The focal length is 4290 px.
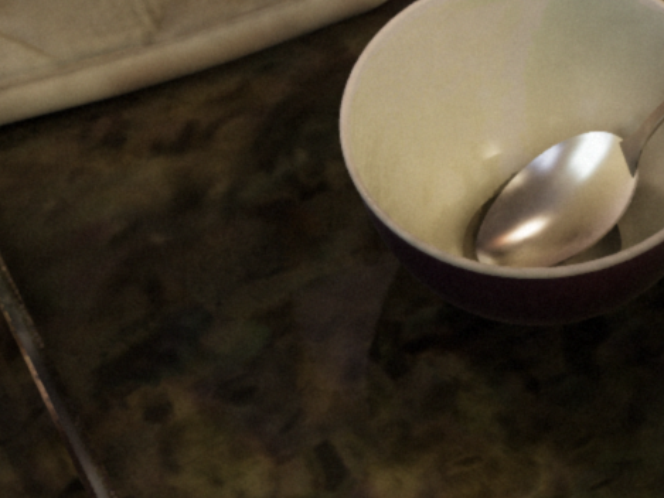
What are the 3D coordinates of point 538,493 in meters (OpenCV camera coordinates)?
(0.059, 0.070, 1.229)

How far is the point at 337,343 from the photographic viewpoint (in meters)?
1.266

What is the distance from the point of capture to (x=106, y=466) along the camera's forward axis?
1.245 m

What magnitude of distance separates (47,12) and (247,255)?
0.107 m

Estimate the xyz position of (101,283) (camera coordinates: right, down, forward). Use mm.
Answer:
(-69, 10, 1285)

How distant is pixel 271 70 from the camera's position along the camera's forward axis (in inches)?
52.42

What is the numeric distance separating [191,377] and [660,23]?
172 mm

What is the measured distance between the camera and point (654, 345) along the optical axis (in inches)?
49.54

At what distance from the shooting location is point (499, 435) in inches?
48.92

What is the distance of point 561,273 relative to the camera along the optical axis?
1196 mm

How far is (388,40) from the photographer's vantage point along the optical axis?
1254mm

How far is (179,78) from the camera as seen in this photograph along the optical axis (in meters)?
1.332

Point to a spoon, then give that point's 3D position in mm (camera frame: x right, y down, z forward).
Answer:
(572,171), at (71, -23, 1272)

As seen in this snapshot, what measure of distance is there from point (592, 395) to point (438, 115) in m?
0.099

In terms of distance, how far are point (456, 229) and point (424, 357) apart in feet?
0.138
